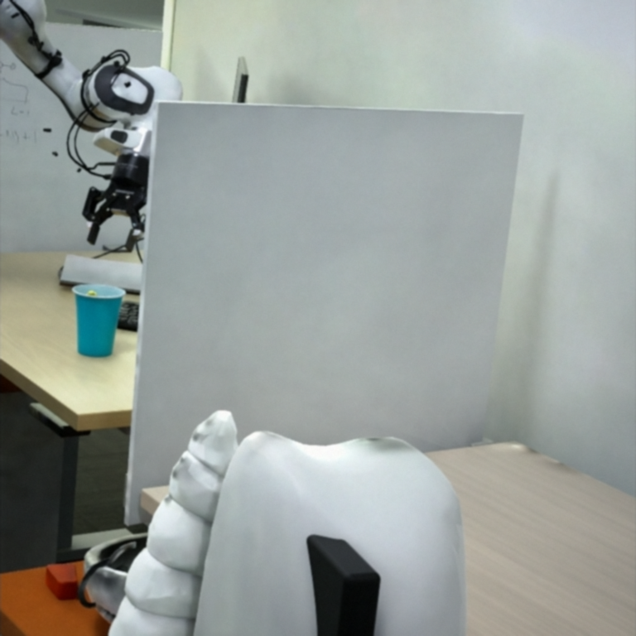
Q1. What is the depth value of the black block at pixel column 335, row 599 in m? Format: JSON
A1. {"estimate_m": 1.21}

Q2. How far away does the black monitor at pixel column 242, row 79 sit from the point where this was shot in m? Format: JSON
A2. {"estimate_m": 2.73}

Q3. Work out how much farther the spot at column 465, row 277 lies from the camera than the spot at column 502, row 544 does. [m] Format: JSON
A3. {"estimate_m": 0.37}

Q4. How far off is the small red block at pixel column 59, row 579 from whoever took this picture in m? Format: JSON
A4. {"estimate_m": 2.17}

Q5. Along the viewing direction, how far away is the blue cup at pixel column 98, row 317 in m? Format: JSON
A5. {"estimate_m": 2.62}

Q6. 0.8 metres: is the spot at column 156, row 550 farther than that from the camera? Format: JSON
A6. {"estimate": true}

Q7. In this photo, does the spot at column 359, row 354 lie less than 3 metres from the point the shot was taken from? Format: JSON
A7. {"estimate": true}

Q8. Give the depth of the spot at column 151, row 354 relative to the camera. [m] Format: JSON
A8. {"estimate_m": 2.13}

